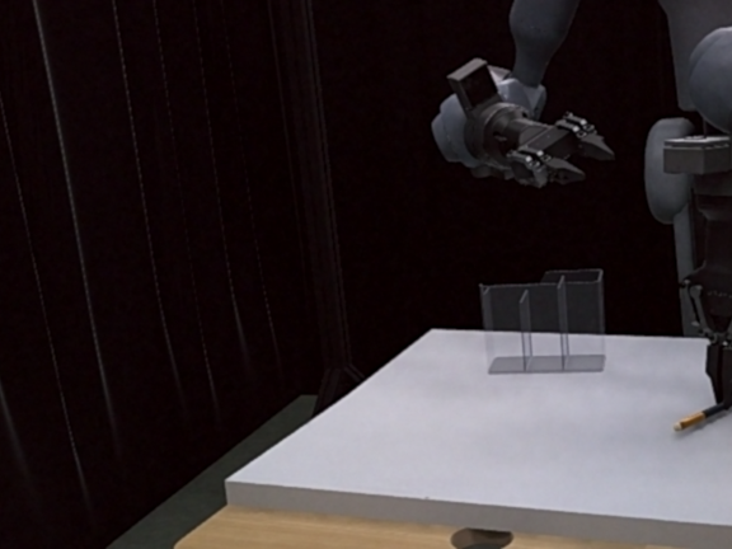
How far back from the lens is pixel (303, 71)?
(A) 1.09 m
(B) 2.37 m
(B)
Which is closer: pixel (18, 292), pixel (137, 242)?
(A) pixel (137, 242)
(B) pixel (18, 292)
(B)
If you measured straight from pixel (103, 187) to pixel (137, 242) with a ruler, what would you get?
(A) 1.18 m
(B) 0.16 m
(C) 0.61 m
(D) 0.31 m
(B)
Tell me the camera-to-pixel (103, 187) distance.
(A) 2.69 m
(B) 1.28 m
(A)
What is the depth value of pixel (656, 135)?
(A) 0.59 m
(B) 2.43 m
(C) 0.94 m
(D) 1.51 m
(D)
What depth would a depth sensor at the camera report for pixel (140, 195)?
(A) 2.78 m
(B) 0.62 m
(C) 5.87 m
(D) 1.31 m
(A)
